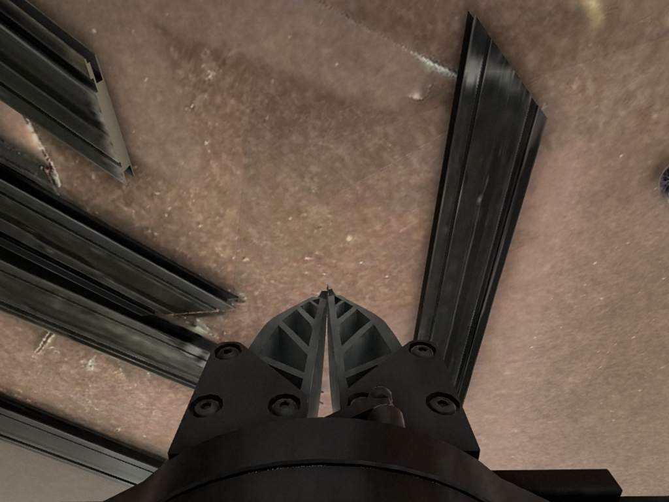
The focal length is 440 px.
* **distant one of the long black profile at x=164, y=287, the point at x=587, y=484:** the long black profile at x=164, y=287
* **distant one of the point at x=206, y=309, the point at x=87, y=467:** the point at x=87, y=467
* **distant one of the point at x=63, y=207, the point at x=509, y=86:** the point at x=63, y=207
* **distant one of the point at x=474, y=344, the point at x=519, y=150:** the point at x=474, y=344
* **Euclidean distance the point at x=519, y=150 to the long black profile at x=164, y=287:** 0.22 m
